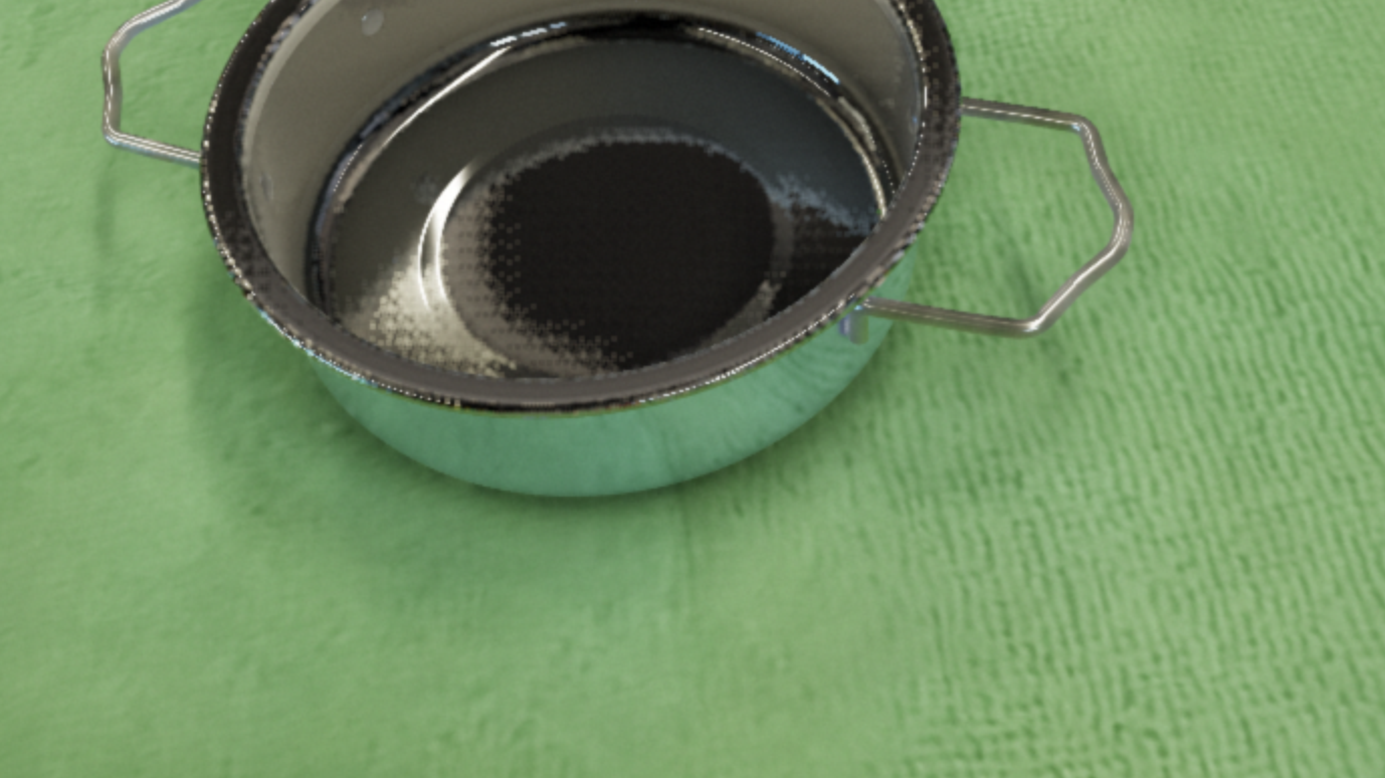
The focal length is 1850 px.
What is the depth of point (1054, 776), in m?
0.208
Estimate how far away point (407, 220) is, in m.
0.270
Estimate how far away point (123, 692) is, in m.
0.224
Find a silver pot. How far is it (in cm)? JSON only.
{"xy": [589, 101], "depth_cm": 28.3}
